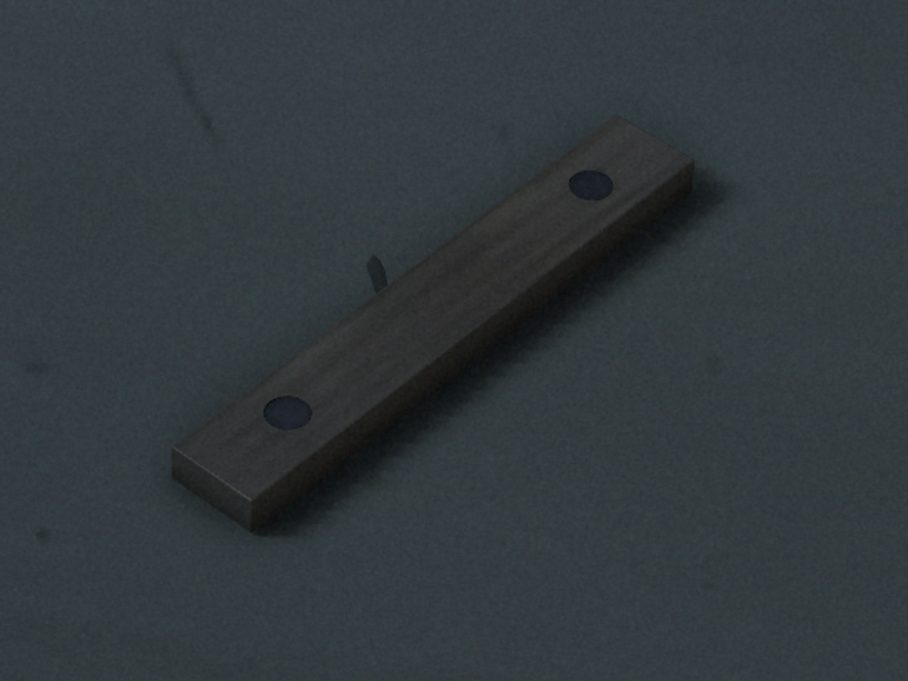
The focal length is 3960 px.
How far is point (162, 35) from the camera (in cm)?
69.6
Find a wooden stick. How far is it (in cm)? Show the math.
Location: (262, 431)
Endpoints: (400, 275), (467, 364)
Size in the image = √((467 - 400)² + (364 - 275)²) = 111 px
Real size ≈ 1.9 cm
Depth = focal length · real size / size in the image = 3960 · 1.9 / 111 = 67.8 cm
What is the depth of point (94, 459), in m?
0.620
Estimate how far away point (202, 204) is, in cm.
66.5
